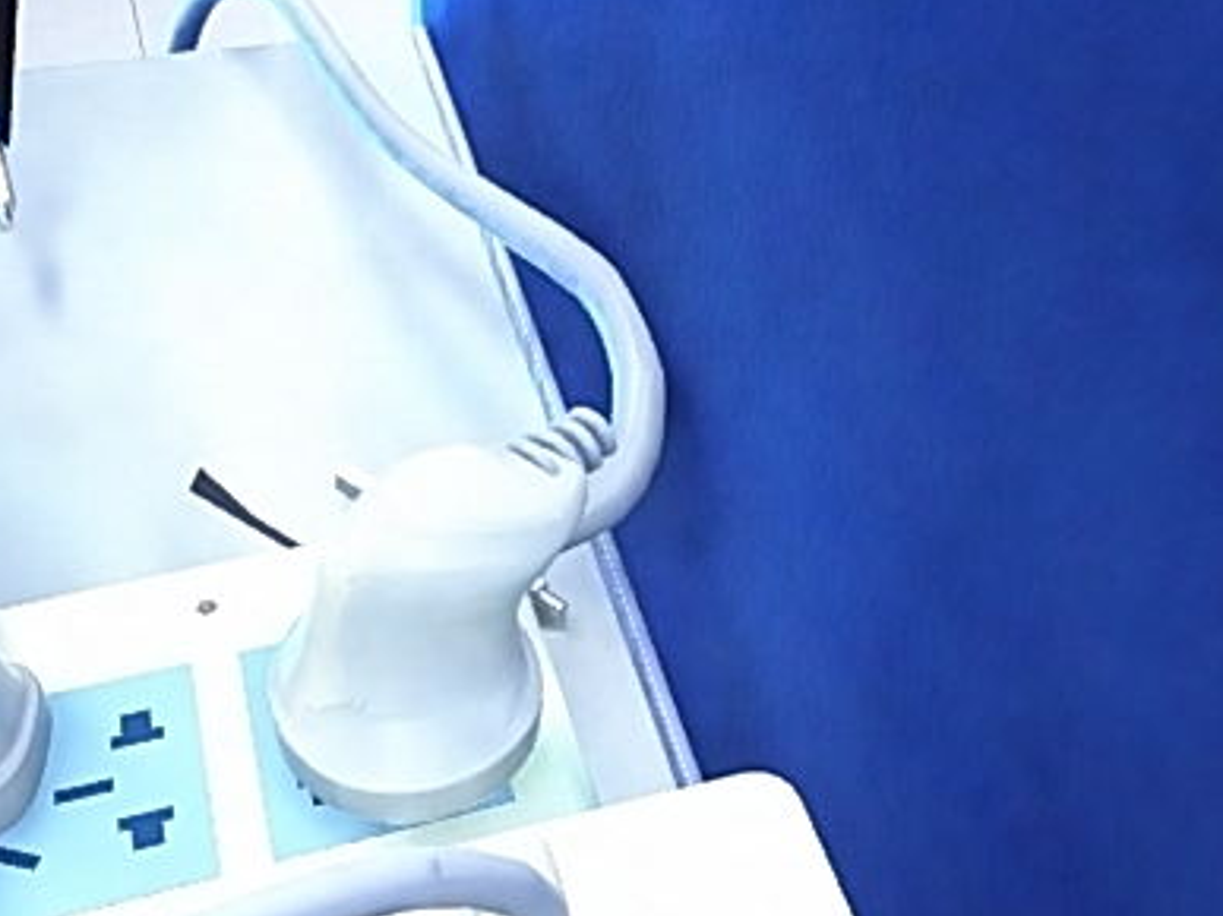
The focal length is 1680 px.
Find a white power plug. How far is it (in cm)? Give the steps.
Pixel: (431, 639)
Edges: (371, 820), (475, 442)
Span in pixels = √((475 - 371)² + (820 - 442)²) = 392 px
Physical span ≈ 5.1 cm
Depth = focal length · physical span / span in pixels = 1680 · 5.1 / 392 = 21.9 cm
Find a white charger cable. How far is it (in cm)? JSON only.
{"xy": [314, 911], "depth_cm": 9.2}
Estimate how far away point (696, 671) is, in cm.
25.6
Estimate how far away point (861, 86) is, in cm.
16.9
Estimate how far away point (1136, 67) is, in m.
0.122
